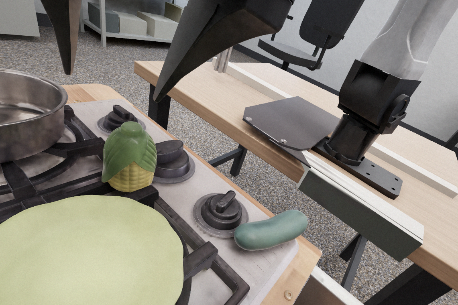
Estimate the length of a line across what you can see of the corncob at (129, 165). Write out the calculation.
Real span ≈ 5.3 cm
Opposite edges: (128, 192), (131, 121)
Span in pixels = √((131 − 128)² + (192 − 121)²) = 71 px
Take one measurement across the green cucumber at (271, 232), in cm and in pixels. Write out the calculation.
Real span ≈ 2.2 cm
Opposite edges: (267, 219), (275, 245)
Span in pixels = √((275 − 267)² + (245 − 219)²) = 27 px
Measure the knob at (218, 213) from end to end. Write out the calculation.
Real span ≈ 3.5 cm
Opposite edges: (203, 218), (241, 206)
Span in pixels = √((241 − 203)² + (218 − 206)²) = 40 px
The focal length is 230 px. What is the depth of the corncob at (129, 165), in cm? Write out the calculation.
Distance = focal length × real span ÷ span in pixels = 230 × 5.3 ÷ 71 = 17.2 cm
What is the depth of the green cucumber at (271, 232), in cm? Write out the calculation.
Distance = focal length × real span ÷ span in pixels = 230 × 2.2 ÷ 27 = 18.7 cm
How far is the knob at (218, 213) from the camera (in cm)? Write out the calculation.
Distance = focal length × real span ÷ span in pixels = 230 × 3.5 ÷ 40 = 20.1 cm
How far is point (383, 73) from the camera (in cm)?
30.6
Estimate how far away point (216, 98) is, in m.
0.451
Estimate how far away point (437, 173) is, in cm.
47.9
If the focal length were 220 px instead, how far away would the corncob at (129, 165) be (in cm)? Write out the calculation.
Distance = focal length × real span ÷ span in pixels = 220 × 5.3 ÷ 71 = 16.4 cm
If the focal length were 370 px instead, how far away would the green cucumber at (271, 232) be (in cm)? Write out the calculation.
Distance = focal length × real span ÷ span in pixels = 370 × 2.2 ÷ 27 = 30.1 cm
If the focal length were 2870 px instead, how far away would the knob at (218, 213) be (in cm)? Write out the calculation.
Distance = focal length × real span ÷ span in pixels = 2870 × 3.5 ÷ 40 = 251.1 cm
